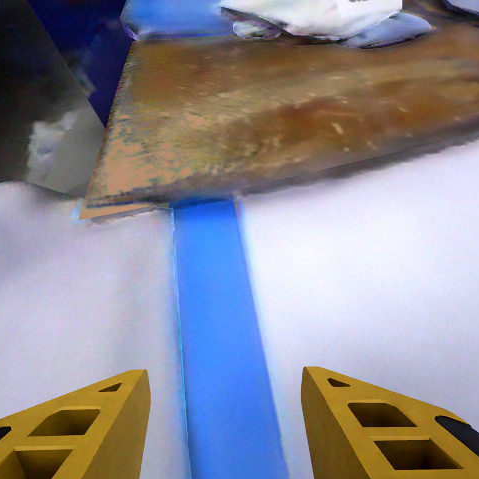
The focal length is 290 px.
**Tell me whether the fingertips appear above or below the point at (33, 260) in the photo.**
The fingertips appear below the point at (33, 260) in the photo.

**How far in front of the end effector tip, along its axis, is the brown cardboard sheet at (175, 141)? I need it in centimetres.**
25.3 centimetres from the fingertips.

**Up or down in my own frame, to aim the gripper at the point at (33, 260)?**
You'd move down.

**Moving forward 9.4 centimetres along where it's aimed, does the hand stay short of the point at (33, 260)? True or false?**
true

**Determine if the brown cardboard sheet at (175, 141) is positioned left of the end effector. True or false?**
true

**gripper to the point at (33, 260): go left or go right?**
Left!

